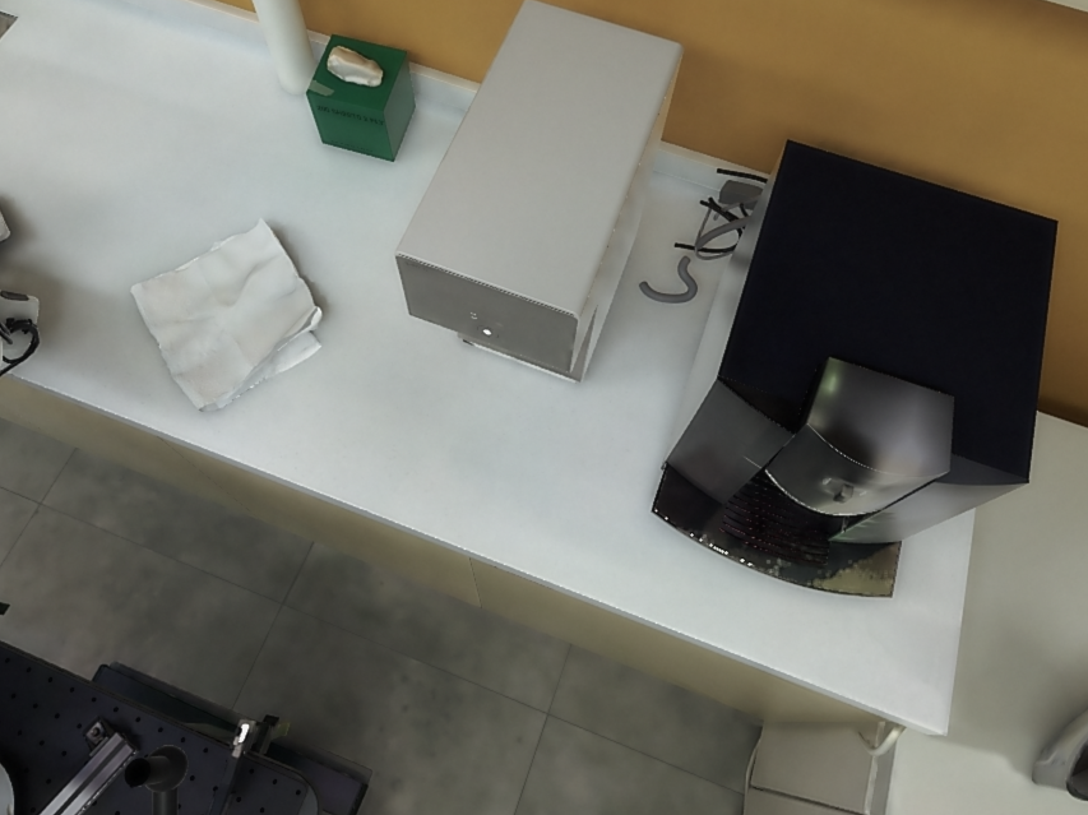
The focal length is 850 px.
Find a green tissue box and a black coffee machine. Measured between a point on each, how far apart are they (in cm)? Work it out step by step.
Green tissue box: at (334, 101), depth ≈ 115.3 cm
Black coffee machine: at (906, 385), depth ≈ 75.0 cm
Offset across the image ≈ 69.9 cm
Depth offset = 115.3 − 75.0 = 40.3 cm
Straight-line distance = √(offset across the image² + depth offset²) = √(69.9² + 40.3²) = 80.7 cm
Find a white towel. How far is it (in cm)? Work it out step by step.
Pixel: (223, 334)
Opposite edges: (162, 354), (302, 279)
Apparent span = √((302 − 162)² + (354 − 279)²) = 159 px
Real span ≈ 19.8 cm
Depth = focal length × real span / apparent span = 850 × 19.8 / 159 = 105.8 cm
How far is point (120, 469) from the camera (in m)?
1.889
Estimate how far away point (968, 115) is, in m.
0.987
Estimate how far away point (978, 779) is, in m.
1.033
